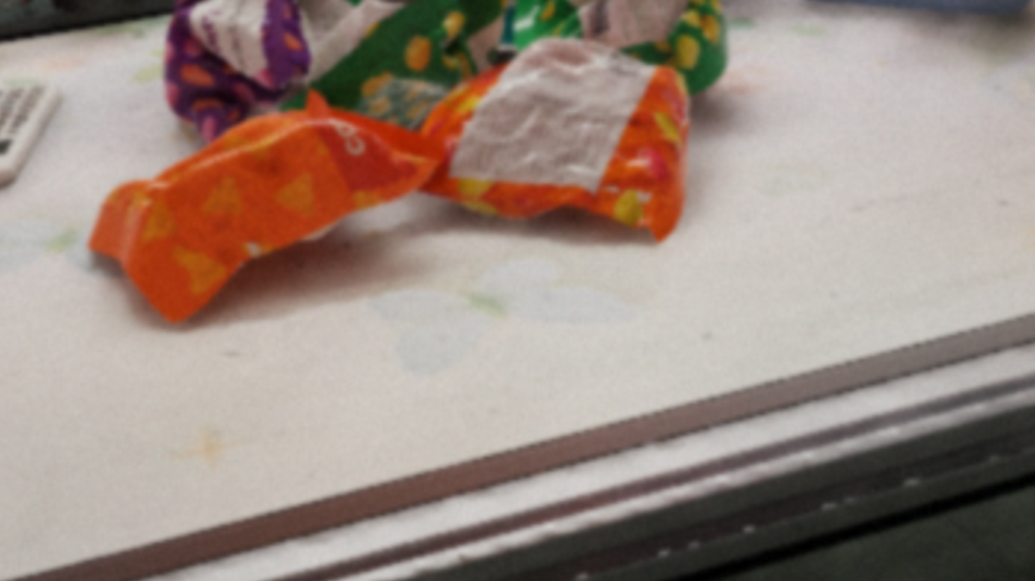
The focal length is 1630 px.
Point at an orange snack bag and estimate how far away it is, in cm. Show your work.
Location: (176, 226)
Edge pixels: (124, 267), (388, 121)
Apparent size = √((388 − 124)² + (267 − 121)²) = 302 px
Actual size ≈ 14.6 cm
Distance = focal length × actual size / apparent size = 1630 × 14.6 / 302 = 78.8 cm
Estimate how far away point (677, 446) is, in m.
0.60
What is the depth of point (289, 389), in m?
0.65
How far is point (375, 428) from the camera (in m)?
0.61
